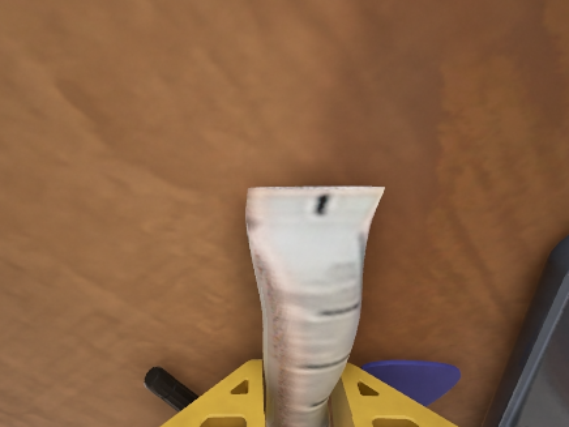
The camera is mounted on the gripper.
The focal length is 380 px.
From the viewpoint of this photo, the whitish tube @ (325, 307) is 8.7 cm away.
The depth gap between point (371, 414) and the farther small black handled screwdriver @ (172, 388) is 2.3 cm.
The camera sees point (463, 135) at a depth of 8.0 cm.
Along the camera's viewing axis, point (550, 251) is 10.0 cm out.
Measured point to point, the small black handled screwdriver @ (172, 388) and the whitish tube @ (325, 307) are 6.1 cm apart.
